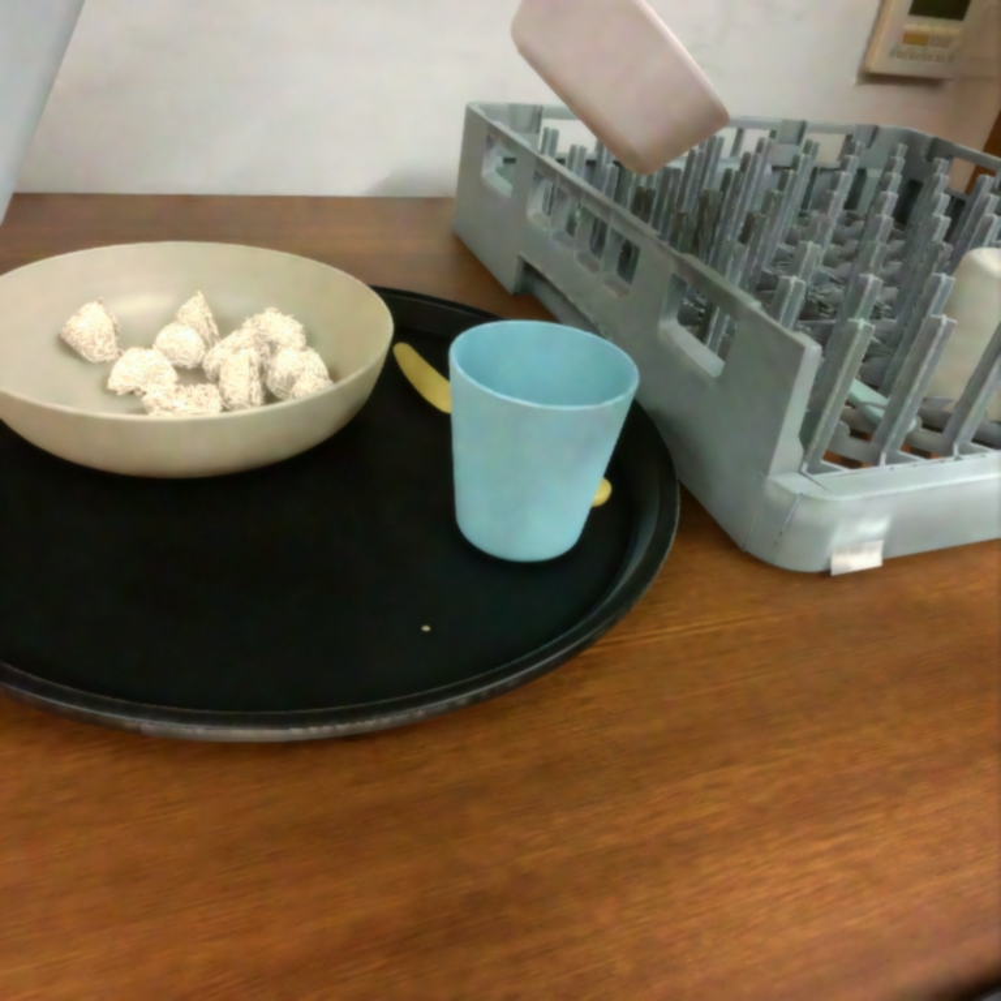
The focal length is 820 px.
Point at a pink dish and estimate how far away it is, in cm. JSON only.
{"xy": [631, 59], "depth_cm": 34.9}
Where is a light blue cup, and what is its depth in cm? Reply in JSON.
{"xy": [541, 387], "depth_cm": 37.2}
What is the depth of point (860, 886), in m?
0.257
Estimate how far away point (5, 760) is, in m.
0.258
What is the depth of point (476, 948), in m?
0.228
